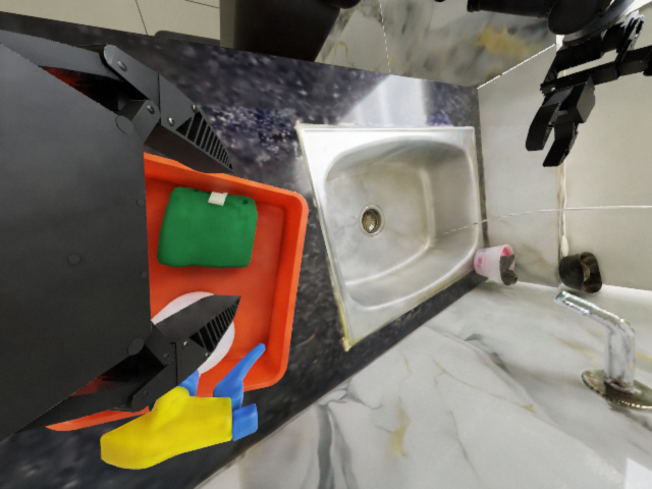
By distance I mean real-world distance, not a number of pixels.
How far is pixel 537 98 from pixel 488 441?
78.9 centimetres

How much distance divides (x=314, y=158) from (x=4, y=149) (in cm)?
36.2

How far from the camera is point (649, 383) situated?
0.31m

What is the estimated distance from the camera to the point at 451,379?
381 millimetres

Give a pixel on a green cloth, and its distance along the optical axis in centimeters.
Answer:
(195,221), 24.4 centimeters

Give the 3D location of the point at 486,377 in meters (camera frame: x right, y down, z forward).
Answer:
(0.309, 0.256, 0.371)

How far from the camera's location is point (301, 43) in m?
0.38

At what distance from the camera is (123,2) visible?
786 mm

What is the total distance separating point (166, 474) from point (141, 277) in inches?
16.89

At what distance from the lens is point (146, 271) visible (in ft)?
0.22

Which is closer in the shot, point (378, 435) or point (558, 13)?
point (378, 435)

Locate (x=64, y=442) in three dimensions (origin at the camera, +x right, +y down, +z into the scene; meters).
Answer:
(-0.317, 0.241, 0.234)

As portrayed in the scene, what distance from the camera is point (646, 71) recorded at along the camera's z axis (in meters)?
0.33

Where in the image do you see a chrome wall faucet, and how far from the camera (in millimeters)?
(619, 389), 300 millimeters

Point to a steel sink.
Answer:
(418, 258)

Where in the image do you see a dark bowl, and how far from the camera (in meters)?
(578, 275), 0.513 meters

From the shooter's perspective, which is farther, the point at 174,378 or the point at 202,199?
the point at 202,199

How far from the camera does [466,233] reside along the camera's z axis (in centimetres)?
68.9

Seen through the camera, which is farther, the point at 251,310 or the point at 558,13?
the point at 558,13

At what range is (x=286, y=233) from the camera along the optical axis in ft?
1.07

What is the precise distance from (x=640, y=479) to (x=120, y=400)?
1.673ft
